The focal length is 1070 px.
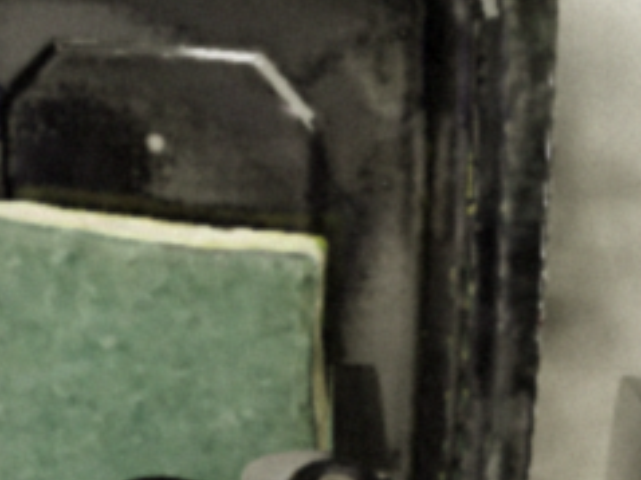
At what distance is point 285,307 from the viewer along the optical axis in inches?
7.63

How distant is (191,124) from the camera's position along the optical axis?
0.210m

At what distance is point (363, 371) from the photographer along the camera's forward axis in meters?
0.163

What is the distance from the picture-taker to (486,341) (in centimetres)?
16.1

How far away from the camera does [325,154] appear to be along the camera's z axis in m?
0.206

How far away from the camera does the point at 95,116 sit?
21.4 centimetres

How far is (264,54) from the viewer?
0.669 ft

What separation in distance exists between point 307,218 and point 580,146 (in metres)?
0.053

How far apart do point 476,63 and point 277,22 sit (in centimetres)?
6.0

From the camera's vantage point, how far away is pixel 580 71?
193 millimetres

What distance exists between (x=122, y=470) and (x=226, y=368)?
1.30 inches

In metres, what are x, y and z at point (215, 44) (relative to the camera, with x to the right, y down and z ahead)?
(-0.020, -0.036, 0.206)

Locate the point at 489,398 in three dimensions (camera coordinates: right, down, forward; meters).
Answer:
(0.026, 0.024, 0.164)

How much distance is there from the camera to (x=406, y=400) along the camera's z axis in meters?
0.215

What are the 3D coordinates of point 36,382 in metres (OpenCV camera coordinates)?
(-0.056, 0.028, 0.211)
